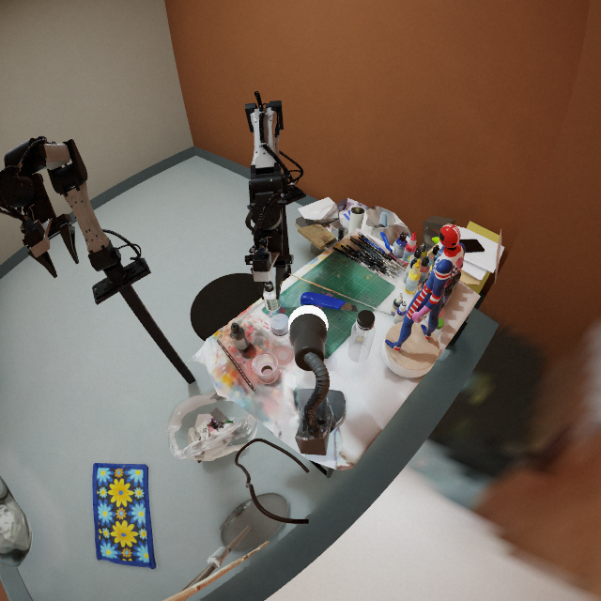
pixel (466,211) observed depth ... 135.6 cm
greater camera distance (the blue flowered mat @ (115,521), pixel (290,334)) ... The blue flowered mat @ (115,521)
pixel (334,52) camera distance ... 127.5 cm
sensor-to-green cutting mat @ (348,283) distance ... 83.9 cm
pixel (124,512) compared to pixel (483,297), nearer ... Pixel (124,512)
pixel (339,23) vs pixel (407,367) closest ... Pixel (407,367)
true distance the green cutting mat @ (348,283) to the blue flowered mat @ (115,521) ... 142.6 cm
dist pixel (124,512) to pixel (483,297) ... 214.7 cm
